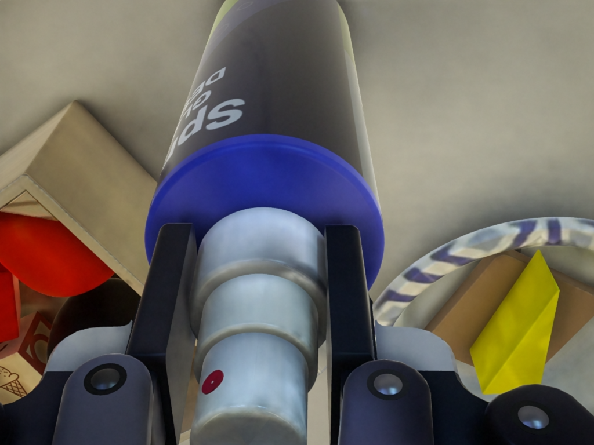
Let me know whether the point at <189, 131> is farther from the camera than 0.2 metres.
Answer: no
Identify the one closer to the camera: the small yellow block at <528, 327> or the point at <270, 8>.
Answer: the point at <270, 8>
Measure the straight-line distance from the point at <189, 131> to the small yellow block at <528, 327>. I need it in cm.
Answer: 19.9 centimetres
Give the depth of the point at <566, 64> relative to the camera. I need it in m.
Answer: 0.268 metres
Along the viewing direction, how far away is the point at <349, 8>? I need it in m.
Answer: 0.256 metres
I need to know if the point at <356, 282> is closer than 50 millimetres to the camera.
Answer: no
